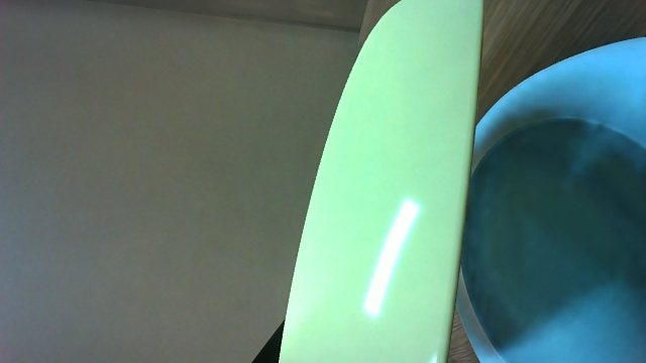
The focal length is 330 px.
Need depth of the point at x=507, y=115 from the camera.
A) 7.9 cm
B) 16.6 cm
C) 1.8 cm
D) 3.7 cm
B
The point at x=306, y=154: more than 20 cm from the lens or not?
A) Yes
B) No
A
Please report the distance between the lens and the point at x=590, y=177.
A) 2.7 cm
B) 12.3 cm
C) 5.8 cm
B
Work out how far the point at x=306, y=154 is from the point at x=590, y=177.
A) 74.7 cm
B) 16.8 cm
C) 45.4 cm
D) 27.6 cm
D
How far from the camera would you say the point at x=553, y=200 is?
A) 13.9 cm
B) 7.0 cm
A
